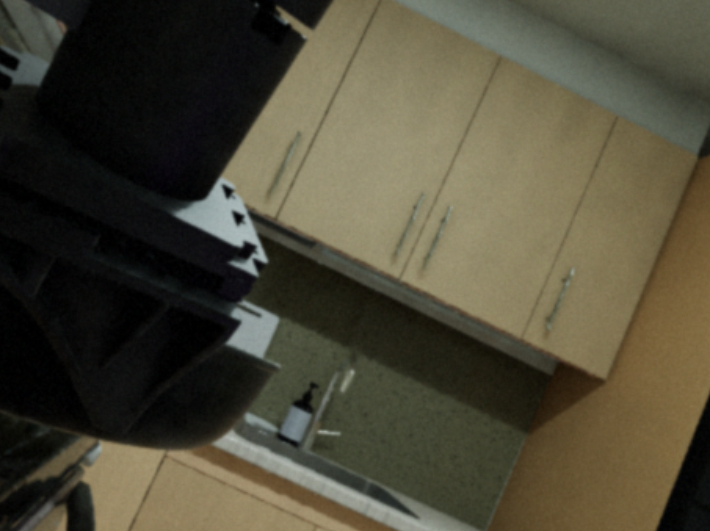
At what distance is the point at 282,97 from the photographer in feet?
6.206

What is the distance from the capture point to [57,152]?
145 mm

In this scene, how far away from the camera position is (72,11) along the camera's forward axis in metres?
0.152

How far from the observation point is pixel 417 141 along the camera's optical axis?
1977mm

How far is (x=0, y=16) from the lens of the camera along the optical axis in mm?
1255

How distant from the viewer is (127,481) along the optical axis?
1396 millimetres

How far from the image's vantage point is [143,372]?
0.693 ft

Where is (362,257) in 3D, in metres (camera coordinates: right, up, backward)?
(-0.004, 0.014, -1.891)

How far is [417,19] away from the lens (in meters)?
2.026

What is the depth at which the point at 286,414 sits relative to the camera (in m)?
2.073
